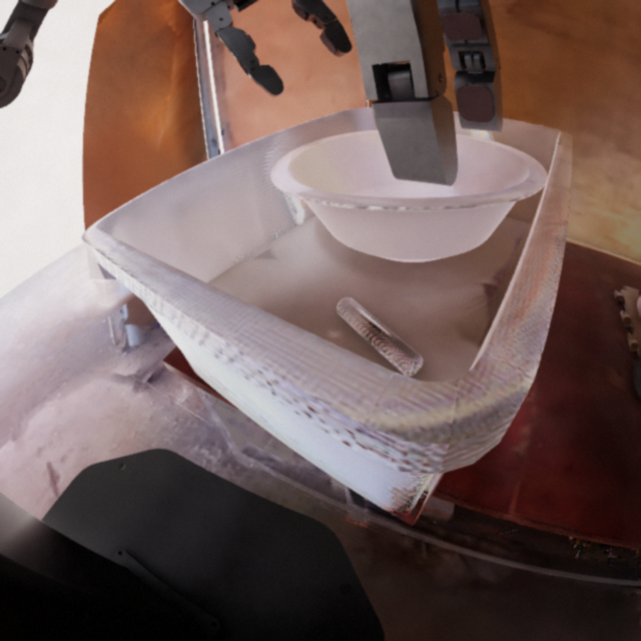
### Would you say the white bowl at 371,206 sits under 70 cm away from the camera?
yes

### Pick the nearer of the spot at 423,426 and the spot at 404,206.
the spot at 423,426

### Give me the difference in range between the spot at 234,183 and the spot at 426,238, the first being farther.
11.5 cm

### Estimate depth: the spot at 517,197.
25.4 cm

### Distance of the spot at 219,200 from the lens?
42.6 cm

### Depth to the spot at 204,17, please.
29.8 cm

